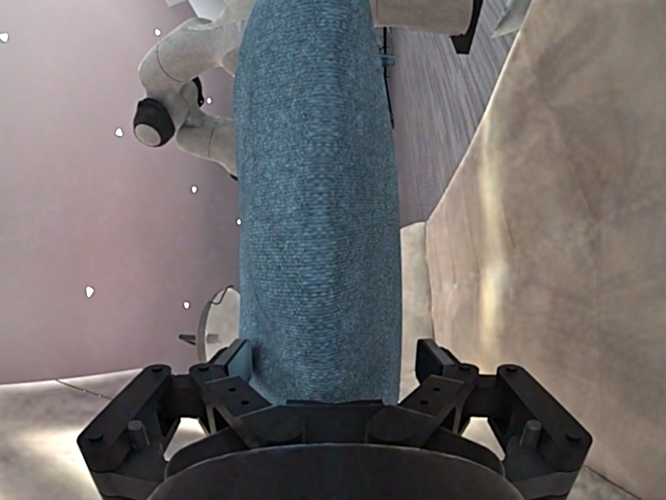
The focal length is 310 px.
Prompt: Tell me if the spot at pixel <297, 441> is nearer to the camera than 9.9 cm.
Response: yes

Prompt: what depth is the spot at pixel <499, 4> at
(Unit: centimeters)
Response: 86.8 cm

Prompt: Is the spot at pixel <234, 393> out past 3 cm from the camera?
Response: yes

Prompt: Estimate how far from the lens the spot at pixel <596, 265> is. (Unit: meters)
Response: 0.233 m

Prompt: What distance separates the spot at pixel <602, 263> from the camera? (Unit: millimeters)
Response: 221 mm

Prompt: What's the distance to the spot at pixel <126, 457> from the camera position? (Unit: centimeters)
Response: 5.9 cm

